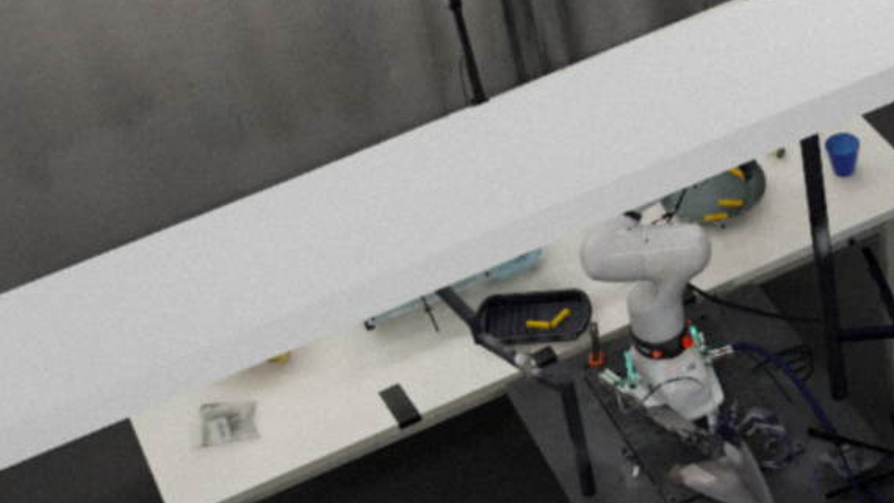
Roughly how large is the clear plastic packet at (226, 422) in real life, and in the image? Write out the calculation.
Actual span ≈ 13.5 cm
Edges: (192, 426), (253, 420)
Span in pixels = √((253 − 192)² + (426 − 420)²) = 61 px
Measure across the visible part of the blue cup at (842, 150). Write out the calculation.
Actual span ≈ 10.1 cm
Edges: (842, 133), (842, 176)
Span in pixels = 176 − 133 = 43 px
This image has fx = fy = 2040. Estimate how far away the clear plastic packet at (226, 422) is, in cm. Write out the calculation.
Depth = focal length × actual span ÷ span in pixels = 2040 × 13.5 ÷ 61 = 451.5 cm
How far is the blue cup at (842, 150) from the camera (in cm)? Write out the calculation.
Depth = focal length × actual span ÷ span in pixels = 2040 × 10.1 ÷ 43 = 479.2 cm
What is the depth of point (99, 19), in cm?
512.1
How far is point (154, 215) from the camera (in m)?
5.519
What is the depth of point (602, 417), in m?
4.243
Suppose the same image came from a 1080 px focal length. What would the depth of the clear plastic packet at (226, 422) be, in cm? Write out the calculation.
Depth = focal length × actual span ÷ span in pixels = 1080 × 13.5 ÷ 61 = 239.0 cm
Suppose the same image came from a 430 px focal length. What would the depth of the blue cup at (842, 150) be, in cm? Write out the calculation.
Depth = focal length × actual span ÷ span in pixels = 430 × 10.1 ÷ 43 = 101.0 cm
